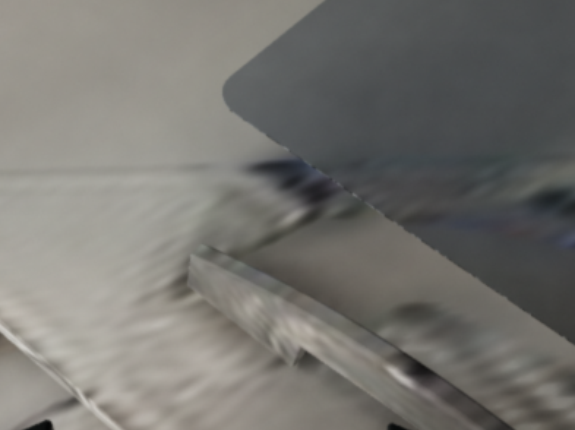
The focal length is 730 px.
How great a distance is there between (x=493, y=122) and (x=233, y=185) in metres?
0.079

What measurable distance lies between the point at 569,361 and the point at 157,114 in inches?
4.70

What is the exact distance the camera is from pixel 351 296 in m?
0.173

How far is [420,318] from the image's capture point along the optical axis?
173mm

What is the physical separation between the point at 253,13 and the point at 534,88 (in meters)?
0.086

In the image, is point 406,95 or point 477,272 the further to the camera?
point 406,95

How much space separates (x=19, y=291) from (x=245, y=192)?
0.199 ft

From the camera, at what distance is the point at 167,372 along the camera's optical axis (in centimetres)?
15.4

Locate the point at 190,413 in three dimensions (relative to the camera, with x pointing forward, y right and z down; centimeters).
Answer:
(14.9, -2.0, 4.2)

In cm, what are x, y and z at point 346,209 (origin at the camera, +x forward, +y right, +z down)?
(18.8, 1.5, -0.1)

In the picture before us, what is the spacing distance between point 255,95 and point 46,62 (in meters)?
0.059

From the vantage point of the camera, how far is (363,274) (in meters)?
0.177

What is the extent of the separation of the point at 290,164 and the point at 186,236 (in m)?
0.036

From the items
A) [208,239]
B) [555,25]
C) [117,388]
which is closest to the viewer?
[117,388]

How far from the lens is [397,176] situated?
19.7 cm

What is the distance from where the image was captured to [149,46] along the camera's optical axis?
0.210 meters

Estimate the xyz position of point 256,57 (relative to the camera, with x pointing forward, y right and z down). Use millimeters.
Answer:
(214, -9, -45)

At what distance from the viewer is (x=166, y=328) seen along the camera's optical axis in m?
0.159

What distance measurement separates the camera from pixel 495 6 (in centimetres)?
24.6

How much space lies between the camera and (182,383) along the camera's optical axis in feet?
0.501

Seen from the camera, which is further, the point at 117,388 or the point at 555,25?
the point at 555,25

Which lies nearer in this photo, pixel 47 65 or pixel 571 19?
pixel 47 65

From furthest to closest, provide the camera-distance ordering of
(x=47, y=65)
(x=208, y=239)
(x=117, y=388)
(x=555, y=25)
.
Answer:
1. (x=555, y=25)
2. (x=47, y=65)
3. (x=208, y=239)
4. (x=117, y=388)
